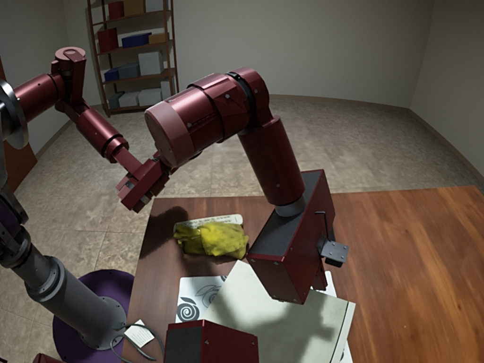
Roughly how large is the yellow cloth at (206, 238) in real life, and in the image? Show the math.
True span ≈ 17.3 cm
Edges: (174, 235), (247, 242)
Span in the image = √((247 − 174)² + (242 − 235)²) = 73 px
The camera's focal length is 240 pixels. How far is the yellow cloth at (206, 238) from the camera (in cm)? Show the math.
Distance = focal length × true span / span in the image = 240 × 17.3 / 73 = 56.9 cm
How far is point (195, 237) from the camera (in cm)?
53.7
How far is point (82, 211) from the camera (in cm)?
163.2
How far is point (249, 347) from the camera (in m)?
0.185
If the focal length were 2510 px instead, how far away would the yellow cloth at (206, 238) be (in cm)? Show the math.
Distance = focal length × true span / span in the image = 2510 × 17.3 / 73 = 594.8 cm
